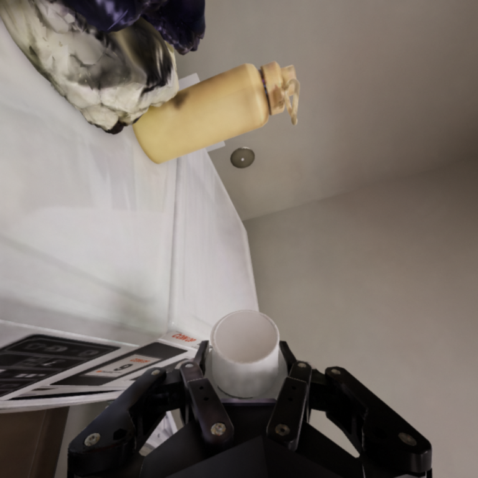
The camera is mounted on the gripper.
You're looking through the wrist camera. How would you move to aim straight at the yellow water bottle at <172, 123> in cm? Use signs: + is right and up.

[-10.4, 26.8]

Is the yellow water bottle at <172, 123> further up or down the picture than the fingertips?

up

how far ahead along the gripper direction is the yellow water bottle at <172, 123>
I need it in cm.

15.6

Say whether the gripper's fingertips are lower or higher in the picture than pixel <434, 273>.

lower

